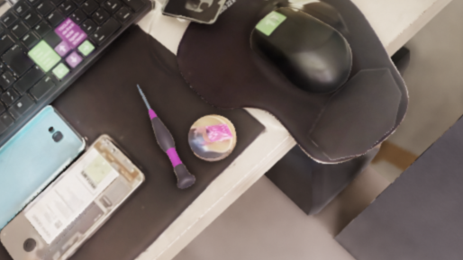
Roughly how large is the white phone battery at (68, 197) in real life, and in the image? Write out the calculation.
True size ≈ 9.3 cm
Edge pixels: (36, 230), (106, 161)
Size in pixels = √((106 − 36)² + (230 − 161)²) = 98 px
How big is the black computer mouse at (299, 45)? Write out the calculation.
True size ≈ 10.0 cm
Edge pixels: (265, 16), (343, 82)
Size in pixels = √((343 − 265)² + (82 − 16)²) = 102 px
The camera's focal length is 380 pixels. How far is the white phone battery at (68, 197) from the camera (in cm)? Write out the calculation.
Depth = focal length × true size ÷ size in pixels = 380 × 9.3 ÷ 98 = 36.1 cm
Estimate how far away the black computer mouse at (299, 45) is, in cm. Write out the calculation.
Depth = focal length × true size ÷ size in pixels = 380 × 10.0 ÷ 102 = 37.3 cm
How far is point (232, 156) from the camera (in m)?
0.36
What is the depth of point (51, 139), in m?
0.41
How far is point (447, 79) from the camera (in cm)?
63.6
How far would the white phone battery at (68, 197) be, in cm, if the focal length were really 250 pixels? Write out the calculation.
Depth = focal length × true size ÷ size in pixels = 250 × 9.3 ÷ 98 = 23.7 cm
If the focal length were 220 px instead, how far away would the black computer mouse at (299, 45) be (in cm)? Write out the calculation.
Depth = focal length × true size ÷ size in pixels = 220 × 10.0 ÷ 102 = 21.6 cm
